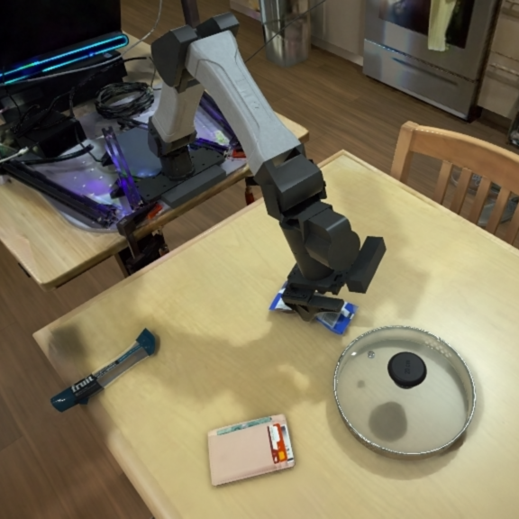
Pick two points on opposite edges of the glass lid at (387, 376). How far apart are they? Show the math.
Real size ≈ 20.3 cm
Opposite edges: (352, 341), (453, 442)
Size in the image = √((453 - 352)² + (442 - 341)²) = 143 px
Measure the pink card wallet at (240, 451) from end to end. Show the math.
Real size ≈ 11.3 cm
Opposite edges: (209, 459), (290, 439)
Size in the image = √((290 - 209)² + (459 - 439)²) = 83 px
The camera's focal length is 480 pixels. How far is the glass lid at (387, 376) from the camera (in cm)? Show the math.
Distance = focal length × real size / size in the image = 480 × 20.3 / 143 = 68.1 cm
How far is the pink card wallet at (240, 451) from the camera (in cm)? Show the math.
Distance = focal length × real size / size in the image = 480 × 11.3 / 83 = 65.3 cm
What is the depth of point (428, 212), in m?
1.006
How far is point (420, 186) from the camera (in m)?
2.268
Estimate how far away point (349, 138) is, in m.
2.549
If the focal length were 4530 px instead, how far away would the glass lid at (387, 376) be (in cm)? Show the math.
Distance = focal length × real size / size in the image = 4530 × 20.3 / 143 = 643.1 cm
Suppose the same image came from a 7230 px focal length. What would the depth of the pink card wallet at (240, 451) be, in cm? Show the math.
Distance = focal length × real size / size in the image = 7230 × 11.3 / 83 = 984.3 cm
